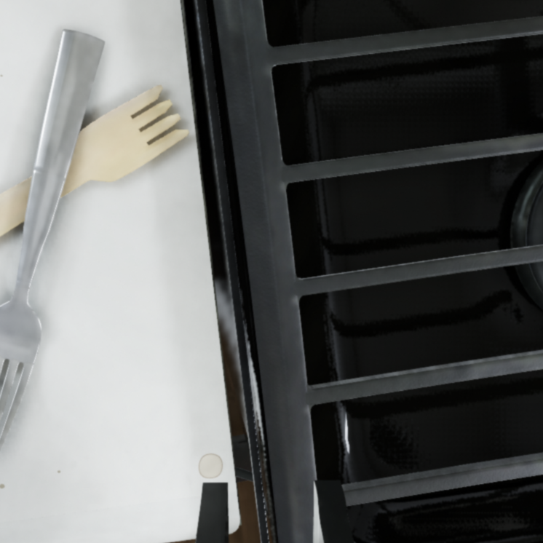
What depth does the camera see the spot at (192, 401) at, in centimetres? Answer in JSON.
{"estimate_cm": 40.0}

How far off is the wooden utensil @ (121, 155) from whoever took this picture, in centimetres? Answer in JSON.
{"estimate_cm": 37.9}

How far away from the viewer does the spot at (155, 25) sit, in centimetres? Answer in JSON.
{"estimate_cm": 37.8}

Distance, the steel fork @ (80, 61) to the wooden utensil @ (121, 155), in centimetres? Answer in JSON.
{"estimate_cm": 4.5}

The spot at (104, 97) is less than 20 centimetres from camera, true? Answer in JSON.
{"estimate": false}

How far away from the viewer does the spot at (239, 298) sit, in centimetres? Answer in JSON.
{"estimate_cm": 39.1}

